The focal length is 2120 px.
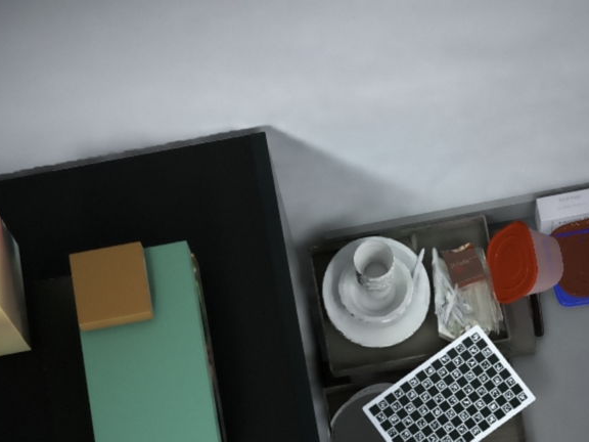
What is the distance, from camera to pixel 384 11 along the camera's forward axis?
3537 mm

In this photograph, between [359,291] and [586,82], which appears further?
[359,291]

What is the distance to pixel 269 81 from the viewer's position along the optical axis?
12.231 feet

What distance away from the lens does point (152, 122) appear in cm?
381.3

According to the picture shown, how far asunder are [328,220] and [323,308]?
0.20 m

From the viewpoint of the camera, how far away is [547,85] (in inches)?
156.02

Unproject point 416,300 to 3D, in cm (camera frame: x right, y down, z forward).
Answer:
(25.9, 16.8, 448.6)

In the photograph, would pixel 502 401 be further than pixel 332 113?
Yes

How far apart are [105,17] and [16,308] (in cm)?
60.6

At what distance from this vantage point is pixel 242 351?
375.9 cm

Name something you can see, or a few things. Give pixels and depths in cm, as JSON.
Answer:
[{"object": "checkered calibration board", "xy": [446, 410], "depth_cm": 437.4}, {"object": "reddish-brown lid", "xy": [587, 273], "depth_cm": 446.3}]

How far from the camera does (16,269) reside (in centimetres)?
378.7

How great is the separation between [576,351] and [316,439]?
987 millimetres

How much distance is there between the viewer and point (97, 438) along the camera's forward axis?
3.58 meters

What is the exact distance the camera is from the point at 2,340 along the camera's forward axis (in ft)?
12.16

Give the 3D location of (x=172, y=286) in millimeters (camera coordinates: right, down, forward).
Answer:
(-211, 114, 3653)

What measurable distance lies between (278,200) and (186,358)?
0.46 metres

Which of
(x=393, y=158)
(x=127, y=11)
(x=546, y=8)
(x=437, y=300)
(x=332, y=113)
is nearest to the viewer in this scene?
(x=127, y=11)
